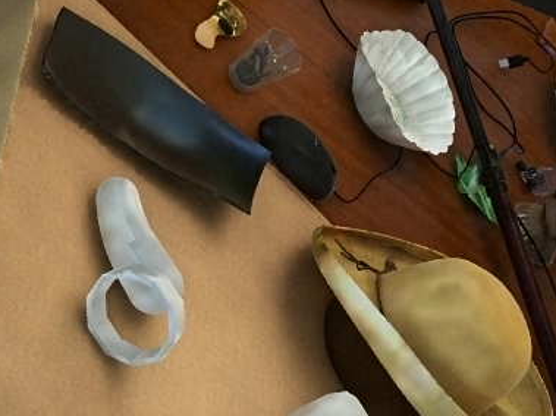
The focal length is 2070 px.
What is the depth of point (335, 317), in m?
2.032
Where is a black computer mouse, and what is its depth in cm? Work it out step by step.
Location: (308, 158)
Endpoints: (264, 118), (334, 188)
Apparent span = sqrt((334 - 264)^2 + (188 - 118)^2) = 99 px
Real span ≈ 10.2 cm
Distance = focal length * real span / apparent span = 2070 * 10.2 / 99 = 213.3 cm
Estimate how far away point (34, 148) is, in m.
1.856
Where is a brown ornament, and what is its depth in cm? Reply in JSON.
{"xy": [553, 230], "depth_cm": 237.0}
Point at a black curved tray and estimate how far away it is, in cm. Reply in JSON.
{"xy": [188, 138], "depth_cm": 199.8}
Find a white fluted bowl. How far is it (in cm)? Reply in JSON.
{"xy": [389, 56], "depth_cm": 233.5}
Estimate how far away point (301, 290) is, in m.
2.040
